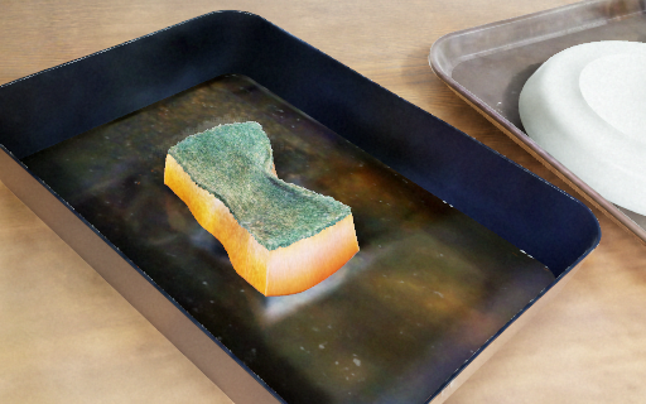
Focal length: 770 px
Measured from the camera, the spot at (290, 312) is 346 millimetres away.
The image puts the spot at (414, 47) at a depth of 553 millimetres.
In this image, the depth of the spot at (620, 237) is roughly 416 millimetres.
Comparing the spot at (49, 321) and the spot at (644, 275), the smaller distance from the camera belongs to the spot at (49, 321).
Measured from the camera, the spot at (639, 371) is 347 millimetres away.
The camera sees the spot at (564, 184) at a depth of 447 millimetres.
